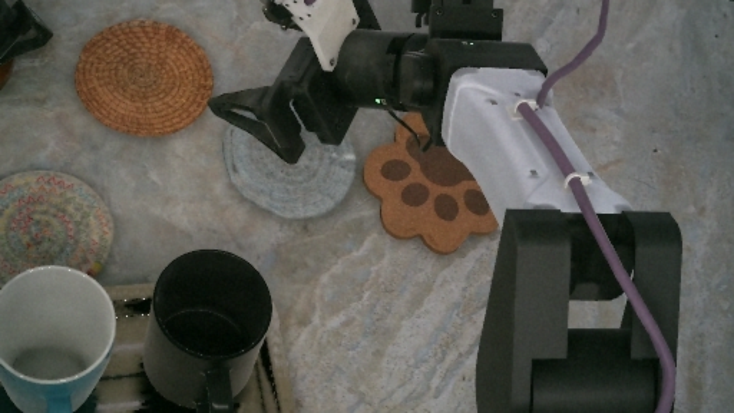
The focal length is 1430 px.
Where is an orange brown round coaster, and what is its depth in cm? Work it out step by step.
Location: (115, 66)
Endpoints: (74, 78), (211, 78)
Size in pixels = 211 - 74 = 137 px
Physical size ~ 10.8 cm
Distance from the camera = focal length * physical size / size in pixels = 1430 * 10.8 / 137 = 112.7 cm
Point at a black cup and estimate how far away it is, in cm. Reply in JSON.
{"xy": [204, 360], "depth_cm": 94.0}
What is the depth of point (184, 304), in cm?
103.9
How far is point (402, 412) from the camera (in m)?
1.058
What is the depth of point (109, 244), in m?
1.064
